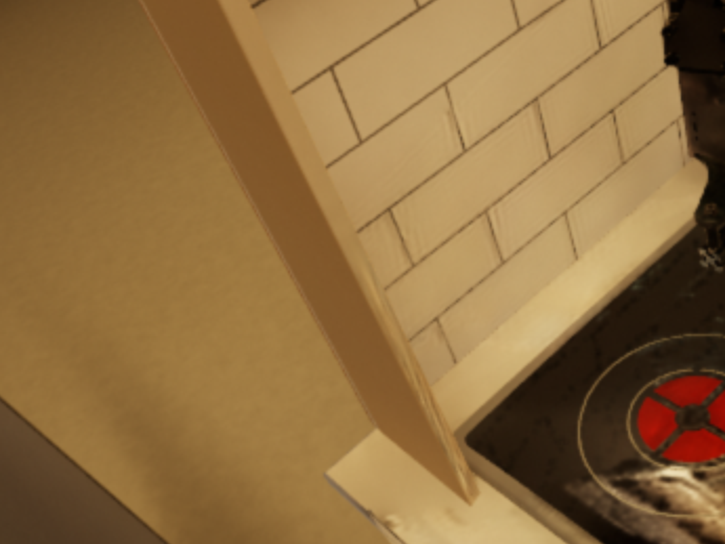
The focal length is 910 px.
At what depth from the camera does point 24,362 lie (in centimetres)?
188.9

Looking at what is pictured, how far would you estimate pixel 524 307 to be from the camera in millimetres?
507

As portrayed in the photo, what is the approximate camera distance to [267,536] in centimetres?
133.4

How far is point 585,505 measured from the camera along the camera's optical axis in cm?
39.3

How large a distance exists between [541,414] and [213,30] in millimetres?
249

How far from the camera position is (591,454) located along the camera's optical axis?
0.412 meters

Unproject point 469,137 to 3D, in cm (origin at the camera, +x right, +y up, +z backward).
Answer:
(5.4, 6.4, -44.0)

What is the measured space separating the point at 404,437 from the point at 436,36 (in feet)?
0.616

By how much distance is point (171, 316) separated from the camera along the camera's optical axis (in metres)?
1.832

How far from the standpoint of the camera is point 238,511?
1391mm

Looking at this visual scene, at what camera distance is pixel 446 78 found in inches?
16.52

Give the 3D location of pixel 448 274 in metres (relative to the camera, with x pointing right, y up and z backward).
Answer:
(0.047, -0.002, -0.465)

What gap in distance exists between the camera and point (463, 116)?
17.06 inches

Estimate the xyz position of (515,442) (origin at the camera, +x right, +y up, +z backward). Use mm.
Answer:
(77, -84, -434)
